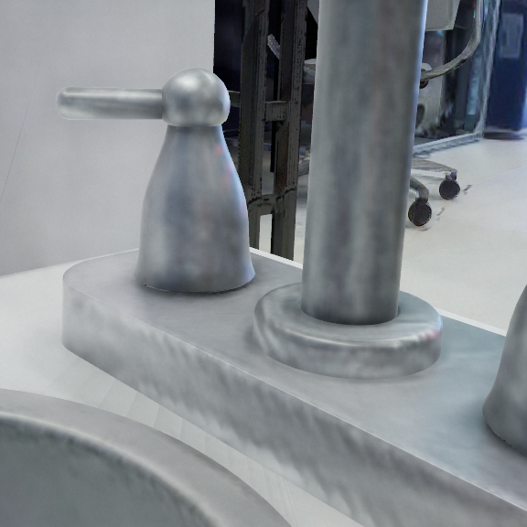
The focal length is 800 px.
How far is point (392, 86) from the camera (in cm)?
14.1
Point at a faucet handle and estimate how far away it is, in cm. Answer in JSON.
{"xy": [217, 254], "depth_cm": 18.9}
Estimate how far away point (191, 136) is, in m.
0.187
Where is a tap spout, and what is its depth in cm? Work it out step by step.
Position in the image: (376, 44)
Edge pixels: (310, 157), (411, 164)
Size in the image = √((411 - 310)² + (164 - 157)²) = 101 px
Physical size ≈ 1.9 cm
Depth = focal length × physical size / size in the image = 800 × 1.9 / 101 = 15.0 cm
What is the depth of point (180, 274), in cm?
18.9
